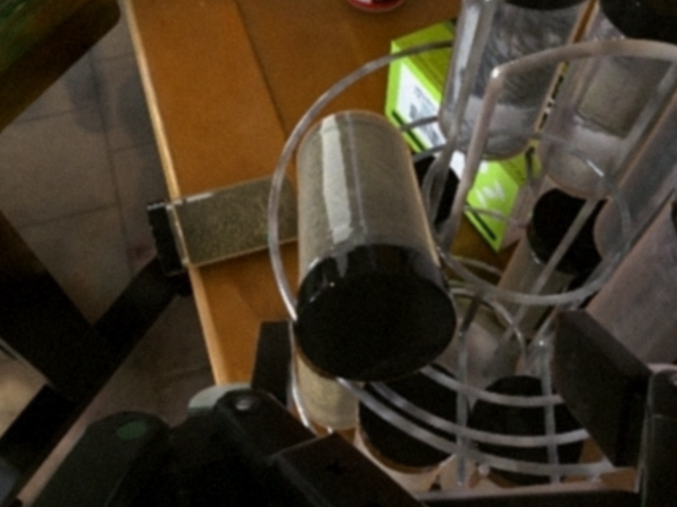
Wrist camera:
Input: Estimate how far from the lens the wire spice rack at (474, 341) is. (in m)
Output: 0.381 m
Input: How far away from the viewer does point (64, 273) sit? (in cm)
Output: 140.5 cm
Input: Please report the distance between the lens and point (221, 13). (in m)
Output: 0.525 m
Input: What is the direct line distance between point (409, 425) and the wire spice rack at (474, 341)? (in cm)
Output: 20.1 cm
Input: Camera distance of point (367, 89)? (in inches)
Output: 19.2 in
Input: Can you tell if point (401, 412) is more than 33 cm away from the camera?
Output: nope
